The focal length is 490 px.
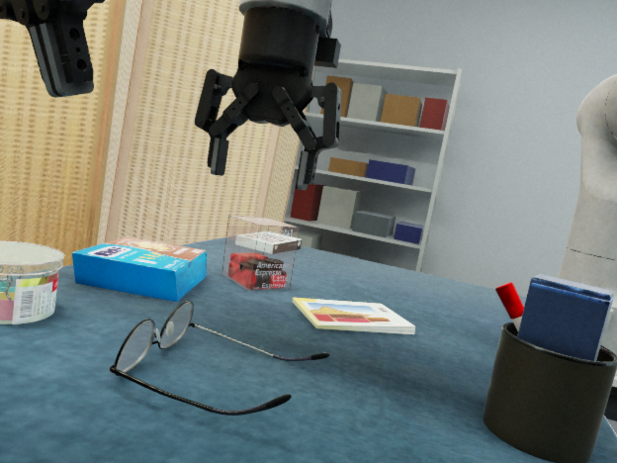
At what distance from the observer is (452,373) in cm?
55.4

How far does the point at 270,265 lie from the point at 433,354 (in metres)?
0.278

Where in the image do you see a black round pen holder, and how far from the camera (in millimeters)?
(553, 427), 396 millimeters

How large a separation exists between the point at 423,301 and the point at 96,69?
29.44 inches

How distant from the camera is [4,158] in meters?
0.951

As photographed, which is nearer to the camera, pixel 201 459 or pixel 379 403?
pixel 201 459

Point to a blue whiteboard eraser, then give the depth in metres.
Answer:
(563, 328), 0.401 metres

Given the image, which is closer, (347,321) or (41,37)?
(41,37)

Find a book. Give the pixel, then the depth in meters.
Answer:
(385,320), 0.676 meters

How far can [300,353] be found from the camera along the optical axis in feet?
1.734

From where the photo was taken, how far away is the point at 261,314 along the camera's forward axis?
2.098ft

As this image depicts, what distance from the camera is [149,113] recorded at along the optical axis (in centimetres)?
142.8

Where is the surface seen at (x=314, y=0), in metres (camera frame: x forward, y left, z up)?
(0.447, -0.006, 0.211)

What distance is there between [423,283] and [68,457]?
2.781ft

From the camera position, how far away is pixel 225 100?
1.545 metres

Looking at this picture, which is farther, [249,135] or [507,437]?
[249,135]

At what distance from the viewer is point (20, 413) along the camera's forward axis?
0.328 meters

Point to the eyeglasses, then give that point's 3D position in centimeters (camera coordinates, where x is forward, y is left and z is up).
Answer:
(176,331), at (48.8, 13.3, -10.1)

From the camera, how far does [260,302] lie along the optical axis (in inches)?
27.25

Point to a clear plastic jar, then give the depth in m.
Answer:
[5,296], 0.456 m

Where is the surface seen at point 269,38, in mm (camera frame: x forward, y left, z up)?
(446, 36, 177)

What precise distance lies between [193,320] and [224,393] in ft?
0.579
